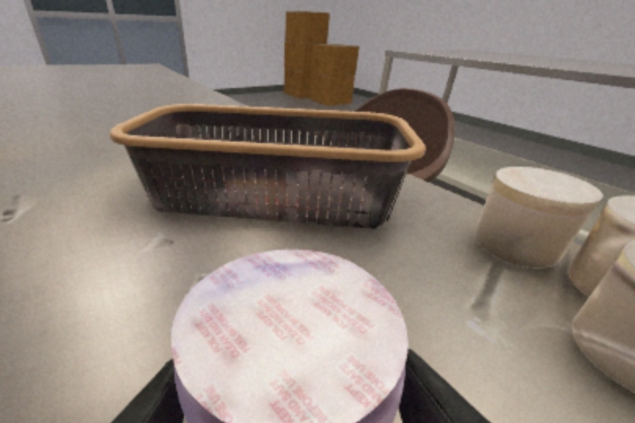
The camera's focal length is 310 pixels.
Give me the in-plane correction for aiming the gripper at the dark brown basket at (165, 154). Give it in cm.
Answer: left 10.2 cm, up 1.5 cm
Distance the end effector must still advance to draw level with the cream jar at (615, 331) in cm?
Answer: about 4.6 cm
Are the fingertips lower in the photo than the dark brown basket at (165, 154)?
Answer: yes
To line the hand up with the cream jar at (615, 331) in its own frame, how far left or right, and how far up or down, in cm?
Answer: right 16.7 cm, down 3.6 cm
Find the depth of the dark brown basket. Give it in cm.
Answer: about 26.2 cm
